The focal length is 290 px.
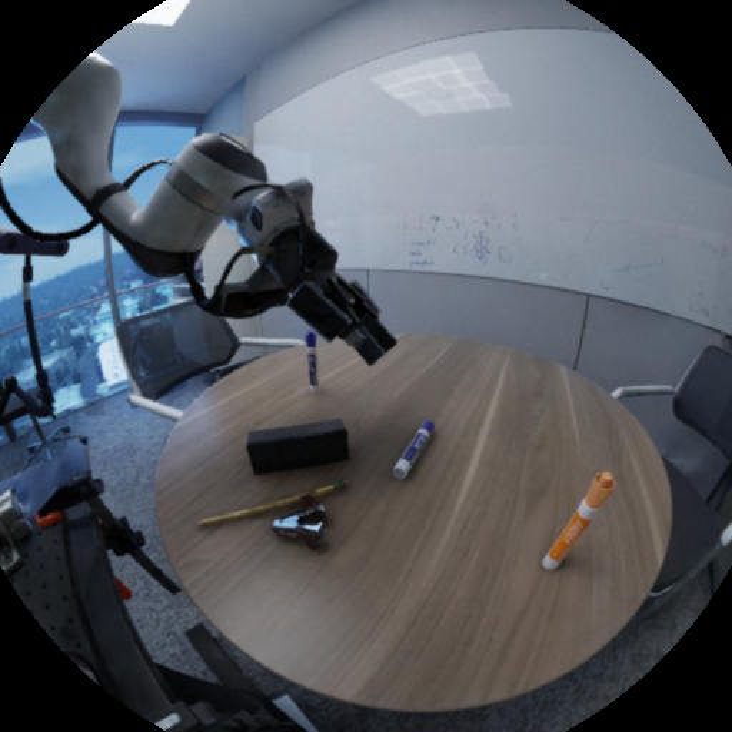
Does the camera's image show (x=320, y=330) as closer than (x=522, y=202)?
Yes

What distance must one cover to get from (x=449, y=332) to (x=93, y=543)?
1.295 metres

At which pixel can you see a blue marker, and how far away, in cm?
[412, 451], 35.4 cm

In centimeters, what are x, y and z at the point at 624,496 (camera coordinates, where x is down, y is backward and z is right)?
(17.0, -23.8, 33.6)

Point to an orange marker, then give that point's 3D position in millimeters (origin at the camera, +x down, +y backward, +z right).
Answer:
(582, 522), at (124, -157, 171)

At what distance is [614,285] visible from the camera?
73.7cm

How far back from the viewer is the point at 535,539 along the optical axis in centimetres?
22.2

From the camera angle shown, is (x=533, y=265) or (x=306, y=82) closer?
(x=533, y=265)

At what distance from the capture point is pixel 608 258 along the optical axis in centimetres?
71.9

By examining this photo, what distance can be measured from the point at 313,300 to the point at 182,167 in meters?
0.202

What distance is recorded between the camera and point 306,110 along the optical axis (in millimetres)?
1225

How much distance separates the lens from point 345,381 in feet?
1.947

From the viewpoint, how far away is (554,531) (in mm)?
226

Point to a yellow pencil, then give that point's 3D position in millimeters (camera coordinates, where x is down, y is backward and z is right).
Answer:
(222, 519), at (167, -253, -156)

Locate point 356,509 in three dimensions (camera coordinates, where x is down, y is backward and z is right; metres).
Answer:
(0.157, -0.286, -0.010)

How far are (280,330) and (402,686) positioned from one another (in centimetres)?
203.3

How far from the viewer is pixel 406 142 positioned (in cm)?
101.2

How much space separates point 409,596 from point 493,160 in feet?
4.203

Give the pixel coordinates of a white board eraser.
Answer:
[325, 442]

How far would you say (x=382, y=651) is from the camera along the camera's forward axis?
0.140 m

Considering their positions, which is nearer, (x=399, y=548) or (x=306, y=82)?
(x=399, y=548)
